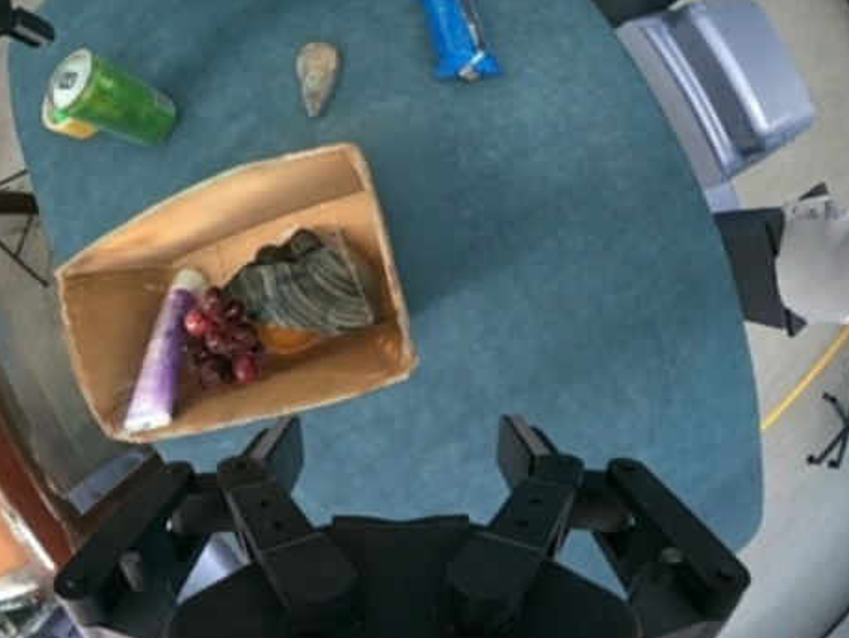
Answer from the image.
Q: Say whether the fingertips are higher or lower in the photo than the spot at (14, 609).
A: higher
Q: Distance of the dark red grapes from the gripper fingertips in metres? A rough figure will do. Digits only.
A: 0.17
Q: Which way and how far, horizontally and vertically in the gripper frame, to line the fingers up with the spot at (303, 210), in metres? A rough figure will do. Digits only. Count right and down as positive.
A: (-0.09, -0.12)
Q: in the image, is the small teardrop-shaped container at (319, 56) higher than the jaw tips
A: yes
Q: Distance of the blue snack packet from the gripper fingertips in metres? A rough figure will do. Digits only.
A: 0.35
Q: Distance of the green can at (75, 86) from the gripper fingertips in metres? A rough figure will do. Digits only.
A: 0.36
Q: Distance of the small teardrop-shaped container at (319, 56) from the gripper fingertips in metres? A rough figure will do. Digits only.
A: 0.36
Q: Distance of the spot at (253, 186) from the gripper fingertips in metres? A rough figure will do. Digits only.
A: 0.18
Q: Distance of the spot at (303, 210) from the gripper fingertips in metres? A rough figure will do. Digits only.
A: 0.26
